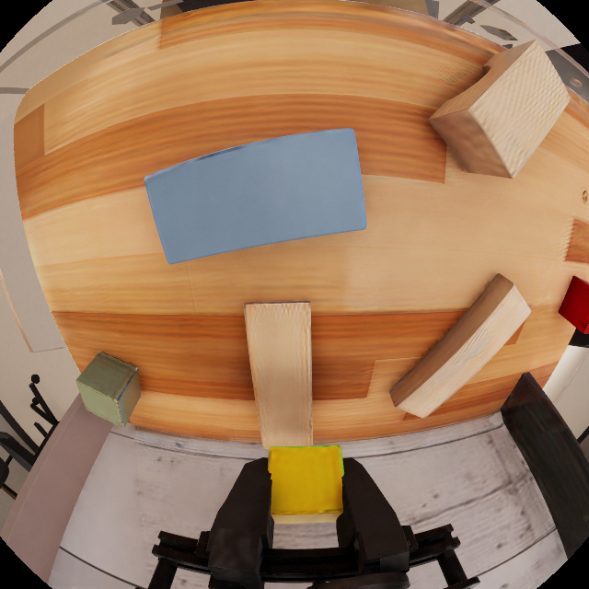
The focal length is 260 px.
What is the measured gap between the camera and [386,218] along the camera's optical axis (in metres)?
0.098

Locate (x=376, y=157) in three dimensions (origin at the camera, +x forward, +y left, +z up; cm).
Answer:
(8.7, -3.1, 5.2)

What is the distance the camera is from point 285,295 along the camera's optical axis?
0.372ft

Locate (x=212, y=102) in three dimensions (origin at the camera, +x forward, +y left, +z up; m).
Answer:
(0.077, 0.031, 0.072)

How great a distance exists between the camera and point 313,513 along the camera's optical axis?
6.8cm

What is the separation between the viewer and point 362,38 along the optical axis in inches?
2.51

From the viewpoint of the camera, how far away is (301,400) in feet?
0.408

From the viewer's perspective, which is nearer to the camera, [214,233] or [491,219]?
[214,233]

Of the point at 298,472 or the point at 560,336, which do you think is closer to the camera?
the point at 298,472

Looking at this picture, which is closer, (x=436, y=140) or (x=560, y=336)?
(x=436, y=140)

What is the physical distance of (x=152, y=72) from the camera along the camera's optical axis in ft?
0.223

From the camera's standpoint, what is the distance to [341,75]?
0.072 m

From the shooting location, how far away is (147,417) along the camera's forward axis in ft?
0.522

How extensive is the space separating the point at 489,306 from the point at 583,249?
0.355ft

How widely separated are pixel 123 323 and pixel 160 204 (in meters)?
0.087

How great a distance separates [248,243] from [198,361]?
0.283ft

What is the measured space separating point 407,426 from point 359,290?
0.397ft

